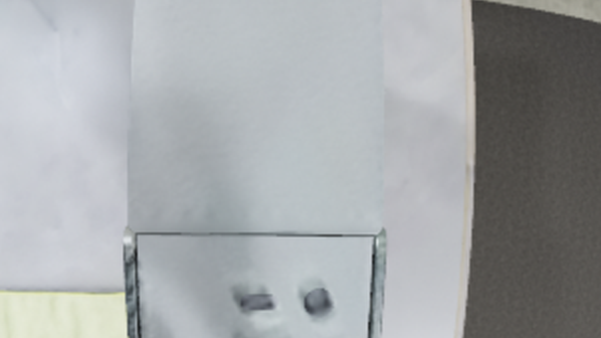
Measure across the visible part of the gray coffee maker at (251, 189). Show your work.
Real span ≈ 10.8 cm
Opposite edges: (127, 189), (384, 189)
Apparent span = 384 - 127 = 257 px
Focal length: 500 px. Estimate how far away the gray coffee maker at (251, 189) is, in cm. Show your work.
Distance from the camera = focal length * real span / apparent span = 500 * 10.8 / 257 = 21.0 cm
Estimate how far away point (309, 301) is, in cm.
20.9
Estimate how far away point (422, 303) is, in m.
0.523
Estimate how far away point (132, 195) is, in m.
0.207
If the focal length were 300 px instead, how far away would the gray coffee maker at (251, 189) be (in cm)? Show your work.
Distance from the camera = focal length * real span / apparent span = 300 * 10.8 / 257 = 12.6 cm
